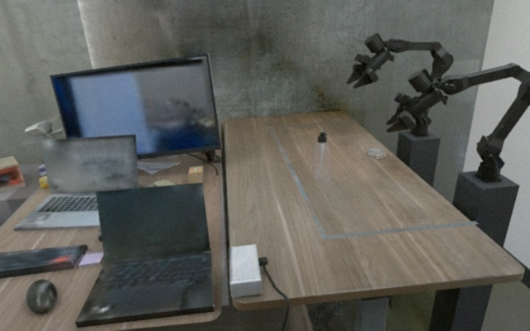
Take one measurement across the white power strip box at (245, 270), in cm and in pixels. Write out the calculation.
Physical span ≈ 7.2 cm
Endpoints: (229, 272), (259, 269)
Apparent span = √((259 - 229)² + (272 - 269)²) = 30 px
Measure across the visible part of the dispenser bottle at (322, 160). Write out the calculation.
Physical span ≈ 14.9 cm
Endpoints: (322, 143), (322, 182)
Apparent span = 182 - 143 = 39 px
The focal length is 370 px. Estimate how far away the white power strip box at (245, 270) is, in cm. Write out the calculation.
Distance from the camera = focal length × physical span / apparent span = 370 × 7.2 / 30 = 88.8 cm
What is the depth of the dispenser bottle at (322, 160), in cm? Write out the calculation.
Distance from the camera = focal length × physical span / apparent span = 370 × 14.9 / 39 = 141.4 cm
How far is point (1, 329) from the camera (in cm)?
85.1
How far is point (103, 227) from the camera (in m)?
1.054
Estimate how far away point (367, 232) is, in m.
1.074
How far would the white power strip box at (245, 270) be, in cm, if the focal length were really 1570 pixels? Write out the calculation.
Distance from the camera = focal length × physical span / apparent span = 1570 × 7.2 / 30 = 376.8 cm
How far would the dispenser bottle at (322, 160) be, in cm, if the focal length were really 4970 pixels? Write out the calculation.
Distance from the camera = focal length × physical span / apparent span = 4970 × 14.9 / 39 = 1898.8 cm
